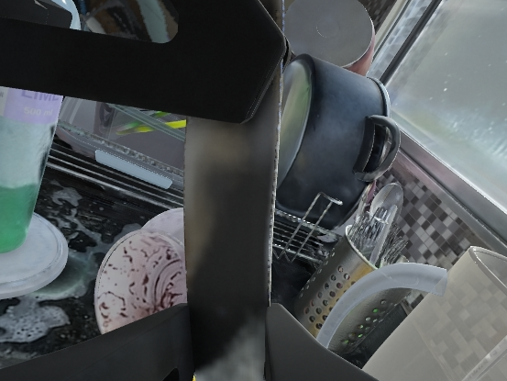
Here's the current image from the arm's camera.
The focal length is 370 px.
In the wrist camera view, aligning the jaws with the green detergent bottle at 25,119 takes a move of 172 mm left and 33 mm up.
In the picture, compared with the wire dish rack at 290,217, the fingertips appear lower.
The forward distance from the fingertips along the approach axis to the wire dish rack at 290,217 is 416 mm.
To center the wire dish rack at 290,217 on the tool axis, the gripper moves 29 mm right and 107 mm down.
